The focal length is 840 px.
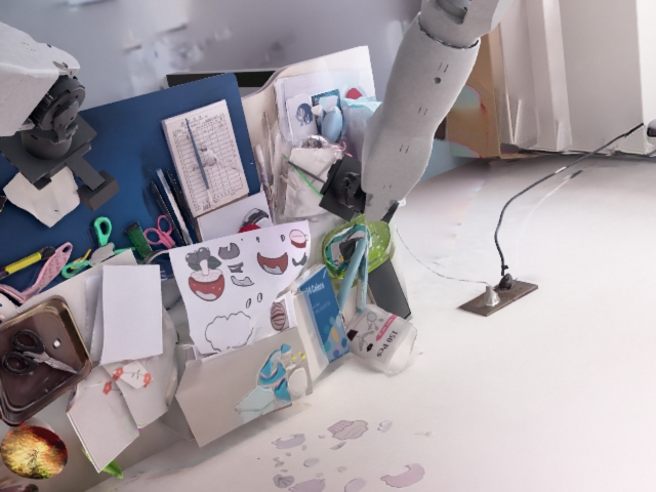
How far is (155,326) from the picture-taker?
53.90 inches

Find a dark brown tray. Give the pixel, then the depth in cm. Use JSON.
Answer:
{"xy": [49, 324], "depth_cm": 126.7}

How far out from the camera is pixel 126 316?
52.49 inches

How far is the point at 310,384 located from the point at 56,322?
0.481 m

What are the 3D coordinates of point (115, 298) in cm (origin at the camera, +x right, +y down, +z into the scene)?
(-33.5, 8.3, 132.1)

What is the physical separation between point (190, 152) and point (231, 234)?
171mm

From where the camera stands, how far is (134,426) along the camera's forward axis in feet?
4.462

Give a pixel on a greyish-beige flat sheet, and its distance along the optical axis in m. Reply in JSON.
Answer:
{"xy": [203, 393], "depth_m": 1.399}

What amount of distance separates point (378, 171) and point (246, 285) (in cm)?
34.1

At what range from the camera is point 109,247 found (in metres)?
1.360

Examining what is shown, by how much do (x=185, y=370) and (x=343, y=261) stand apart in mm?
449

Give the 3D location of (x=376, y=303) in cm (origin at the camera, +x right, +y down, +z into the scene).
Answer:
(10.2, 12.2, 175.9)

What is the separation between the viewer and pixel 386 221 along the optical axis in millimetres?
1488

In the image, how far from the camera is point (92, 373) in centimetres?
131.9

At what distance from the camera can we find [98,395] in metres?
1.325

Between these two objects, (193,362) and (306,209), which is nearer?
(193,362)

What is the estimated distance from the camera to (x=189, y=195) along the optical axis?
4.734ft

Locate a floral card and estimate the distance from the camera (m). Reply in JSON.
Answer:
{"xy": [153, 398], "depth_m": 1.372}

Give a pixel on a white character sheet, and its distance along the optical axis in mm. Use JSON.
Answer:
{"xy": [210, 289], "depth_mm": 1418}

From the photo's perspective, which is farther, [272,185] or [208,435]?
[272,185]

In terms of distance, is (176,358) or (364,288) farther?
(364,288)
